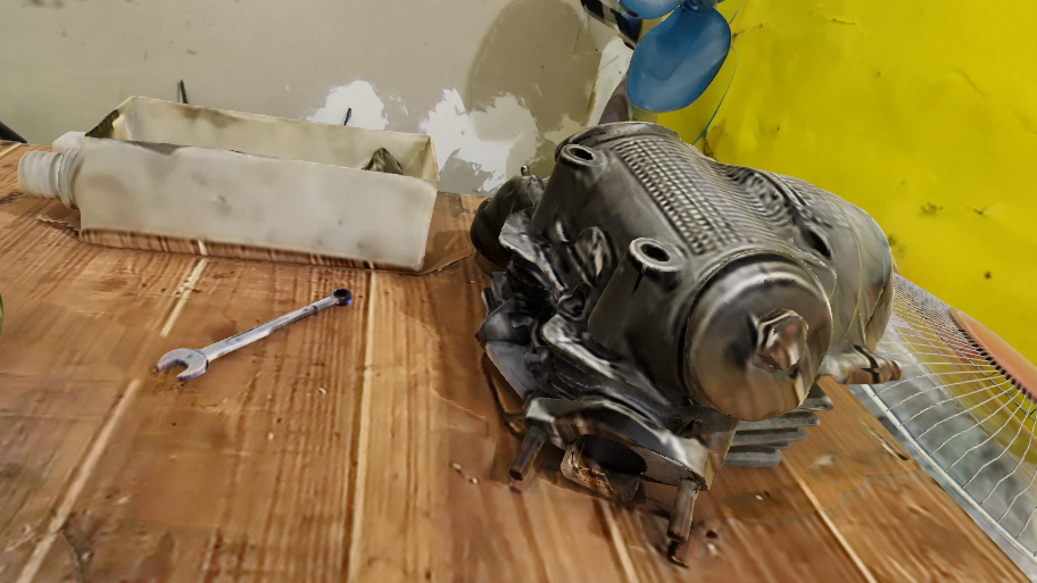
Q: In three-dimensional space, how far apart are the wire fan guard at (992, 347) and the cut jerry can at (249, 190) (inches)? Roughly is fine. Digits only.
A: 25
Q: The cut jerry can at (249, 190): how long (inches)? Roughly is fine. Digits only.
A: 9
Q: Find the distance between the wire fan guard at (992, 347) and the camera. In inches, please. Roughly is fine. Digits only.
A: 22
